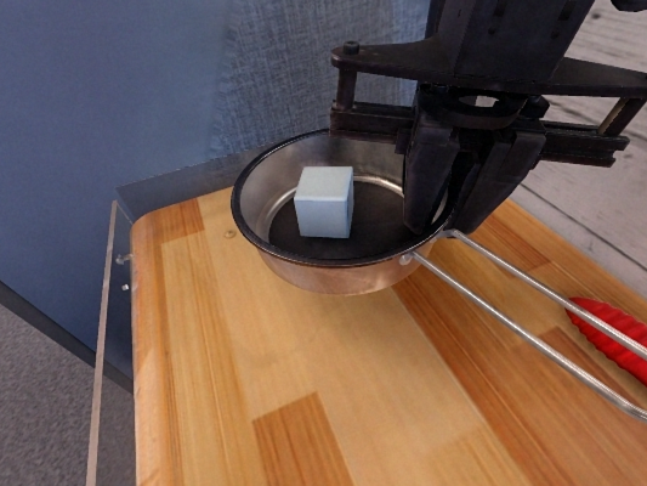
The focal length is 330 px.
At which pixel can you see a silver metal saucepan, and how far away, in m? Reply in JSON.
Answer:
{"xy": [266, 203], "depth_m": 0.169}

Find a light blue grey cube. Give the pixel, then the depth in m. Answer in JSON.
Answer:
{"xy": [325, 196], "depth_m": 0.137}

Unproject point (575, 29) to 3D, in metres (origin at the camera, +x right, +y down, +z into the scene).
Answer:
(0.065, -0.055, 0.085)

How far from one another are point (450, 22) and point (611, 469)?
168mm

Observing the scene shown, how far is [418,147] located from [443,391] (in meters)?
0.105

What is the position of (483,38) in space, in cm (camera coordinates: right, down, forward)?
(4.3, -5.5, 8.8)

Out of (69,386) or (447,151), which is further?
(69,386)

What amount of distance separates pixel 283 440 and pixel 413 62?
148mm

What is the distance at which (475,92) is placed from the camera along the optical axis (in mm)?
117

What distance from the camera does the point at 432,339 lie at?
0.527 feet

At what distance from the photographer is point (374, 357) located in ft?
0.513

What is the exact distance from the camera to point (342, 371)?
153 mm

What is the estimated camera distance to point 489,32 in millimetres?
87

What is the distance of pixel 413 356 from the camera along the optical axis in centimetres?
15.6

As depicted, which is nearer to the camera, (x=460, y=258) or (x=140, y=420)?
(x=140, y=420)

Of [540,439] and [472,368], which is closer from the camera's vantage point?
[540,439]

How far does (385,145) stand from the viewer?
0.167m

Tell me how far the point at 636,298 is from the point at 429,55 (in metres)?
0.165

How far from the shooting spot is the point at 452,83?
0.097m
